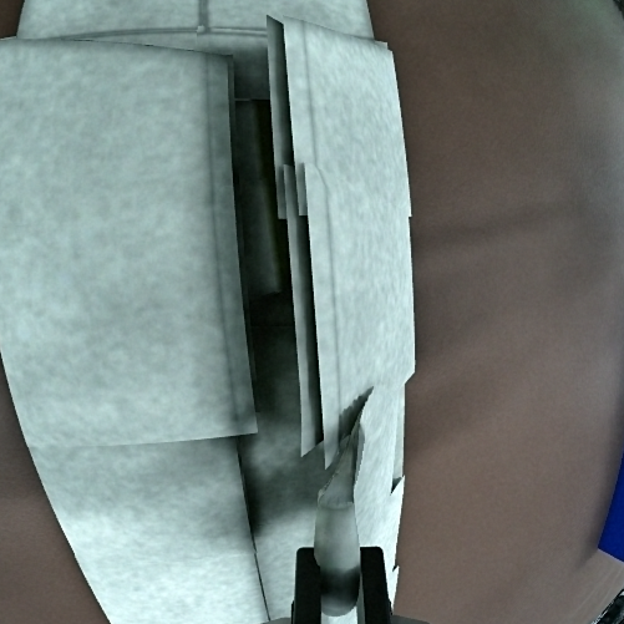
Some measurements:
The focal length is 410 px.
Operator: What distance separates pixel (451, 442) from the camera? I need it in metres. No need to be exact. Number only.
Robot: 0.20
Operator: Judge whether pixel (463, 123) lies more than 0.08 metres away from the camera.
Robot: yes
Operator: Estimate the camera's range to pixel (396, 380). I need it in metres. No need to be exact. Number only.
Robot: 0.15
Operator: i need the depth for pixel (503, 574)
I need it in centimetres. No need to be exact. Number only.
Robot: 26
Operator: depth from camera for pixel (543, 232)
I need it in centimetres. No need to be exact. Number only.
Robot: 21
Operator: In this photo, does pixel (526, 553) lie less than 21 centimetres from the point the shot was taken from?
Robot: no
